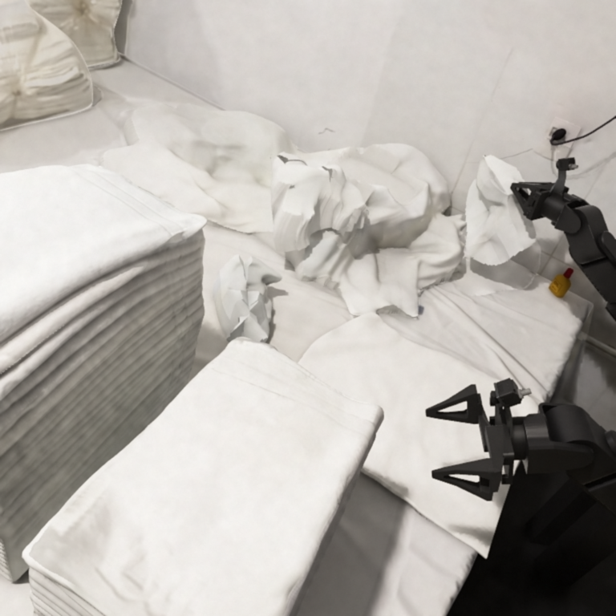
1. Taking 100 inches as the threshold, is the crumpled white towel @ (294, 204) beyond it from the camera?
no
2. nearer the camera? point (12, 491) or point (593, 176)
point (12, 491)
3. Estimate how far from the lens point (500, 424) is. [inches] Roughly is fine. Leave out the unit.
29
